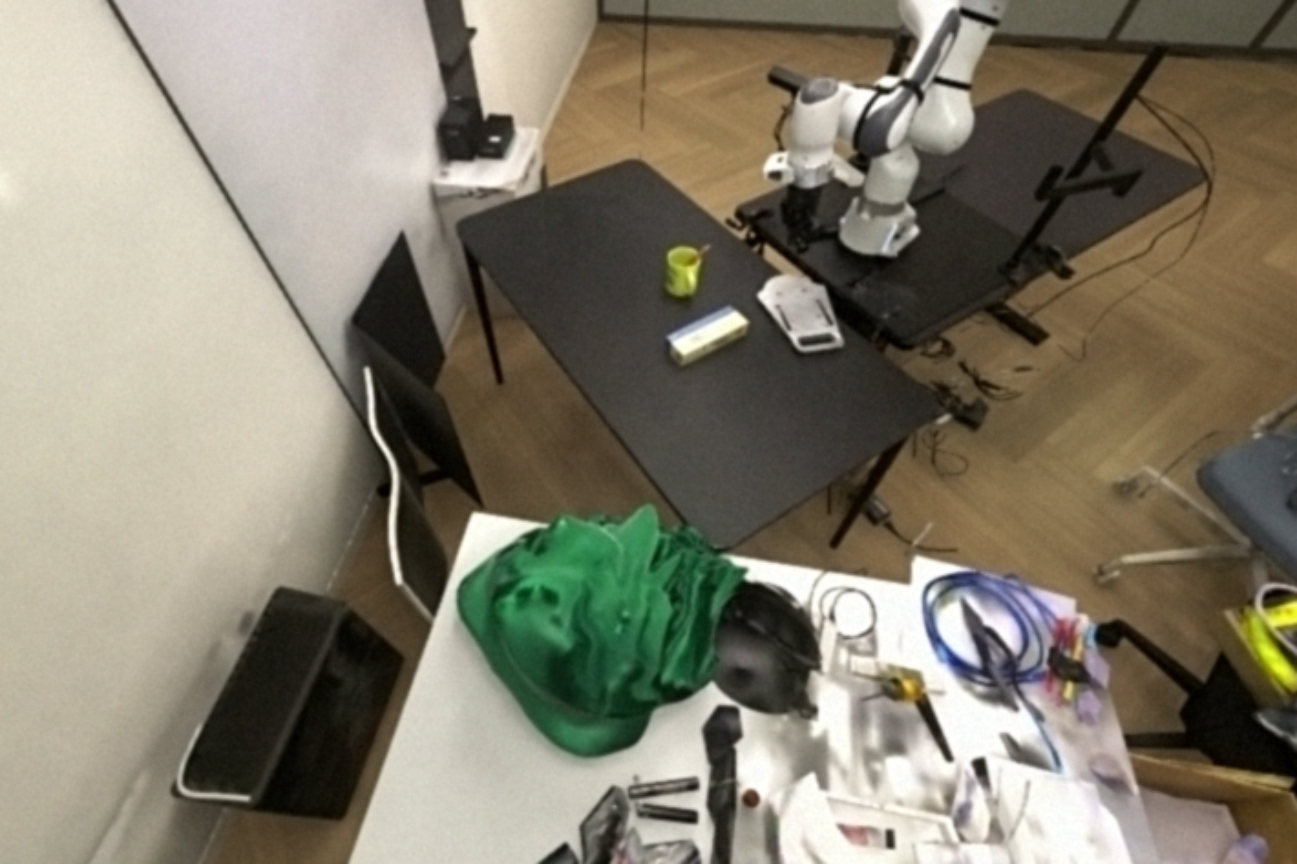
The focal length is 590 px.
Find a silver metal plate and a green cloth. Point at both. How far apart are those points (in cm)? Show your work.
Silver metal plate: at (791, 305), depth: about 153.8 cm
Green cloth: at (565, 629), depth: about 86.3 cm
Gap across the image: about 82.4 cm
Depth gap = 153.8 - 86.3 = 67.5 cm
Straight-line distance = sqrt(gap across the image^2 + depth gap^2) = sqrt(82.4^2 + 67.5^2) = 106.5 cm
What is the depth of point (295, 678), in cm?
128.1
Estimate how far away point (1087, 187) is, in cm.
116.0
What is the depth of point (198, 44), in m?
1.134
